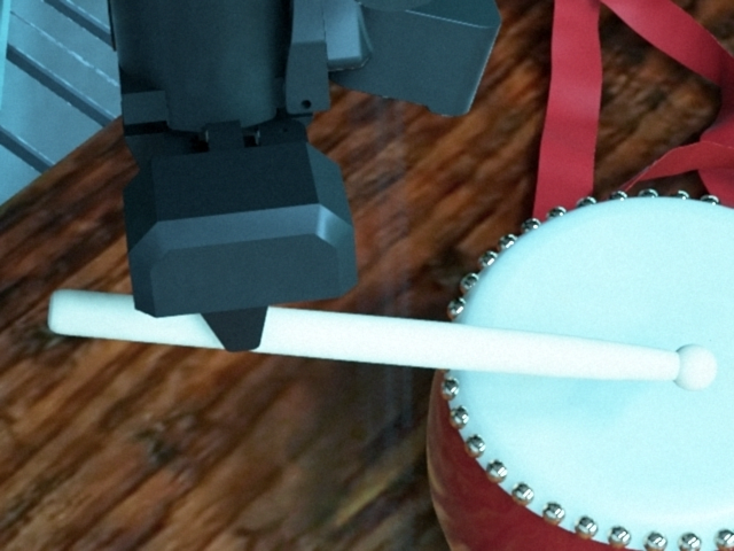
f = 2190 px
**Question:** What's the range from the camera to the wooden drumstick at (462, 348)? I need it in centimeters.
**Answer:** 72.1

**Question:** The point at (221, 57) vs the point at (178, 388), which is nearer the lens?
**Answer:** point at (221, 57)

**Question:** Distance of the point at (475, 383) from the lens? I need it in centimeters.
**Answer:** 79.7

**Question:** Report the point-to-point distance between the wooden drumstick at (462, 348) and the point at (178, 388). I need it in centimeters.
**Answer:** 25.4

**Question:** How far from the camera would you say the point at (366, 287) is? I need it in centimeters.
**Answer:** 98.1

